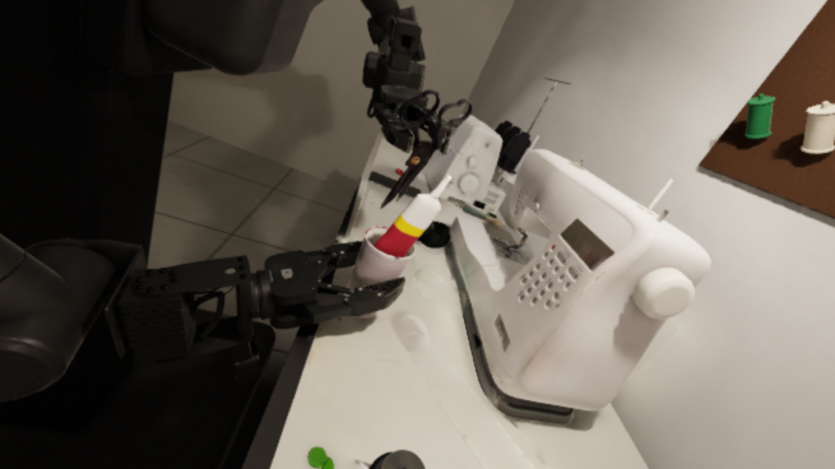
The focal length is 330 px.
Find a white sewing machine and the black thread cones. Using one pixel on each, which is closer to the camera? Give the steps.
White sewing machine: pixel (640, 269), depth ≈ 36.9 cm
Black thread cones: pixel (519, 142), depth ≈ 97.4 cm
Comparison: 36.9 < 97.4
Closer: white sewing machine
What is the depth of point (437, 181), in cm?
104.9
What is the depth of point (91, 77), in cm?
38.0
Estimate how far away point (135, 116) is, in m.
0.459
